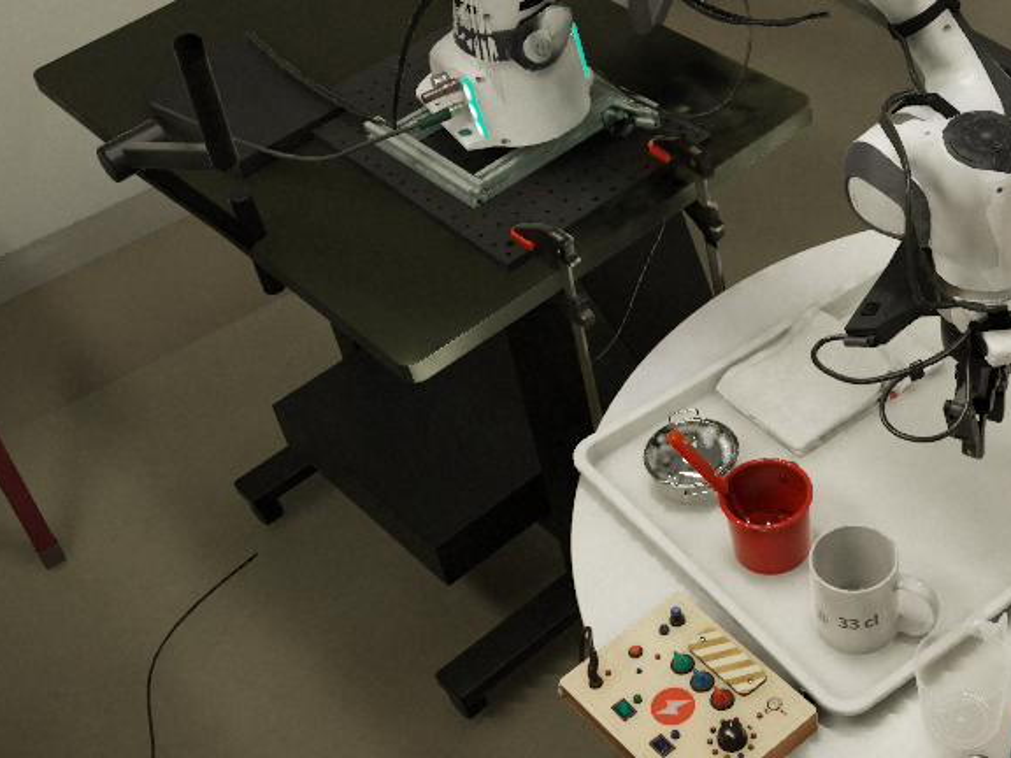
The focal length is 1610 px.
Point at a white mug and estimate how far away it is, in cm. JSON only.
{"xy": [859, 606], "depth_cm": 144.4}
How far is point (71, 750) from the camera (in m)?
2.442
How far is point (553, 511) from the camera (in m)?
2.342
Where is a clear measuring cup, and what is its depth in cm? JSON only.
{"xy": [946, 679], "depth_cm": 145.3}
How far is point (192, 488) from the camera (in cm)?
281.8
